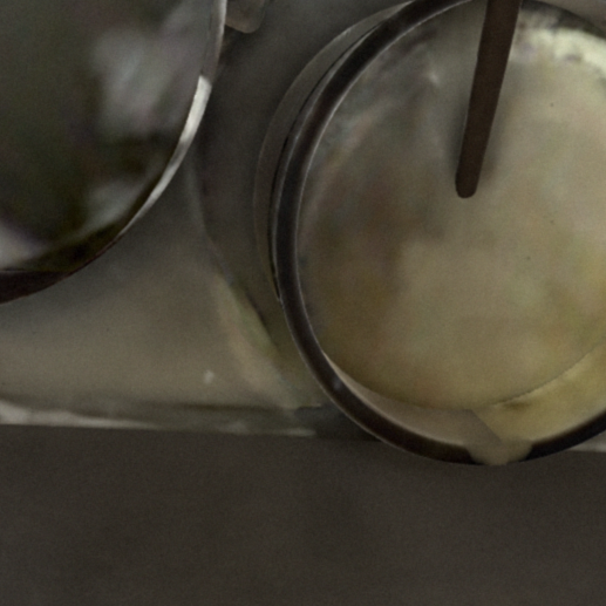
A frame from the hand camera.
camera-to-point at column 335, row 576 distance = 33.7 centimetres
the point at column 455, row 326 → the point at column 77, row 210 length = 19.4 centimetres
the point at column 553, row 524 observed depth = 41.0 centimetres
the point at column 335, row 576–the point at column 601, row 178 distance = 23.4 centimetres
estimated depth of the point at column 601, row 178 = 38.9 centimetres
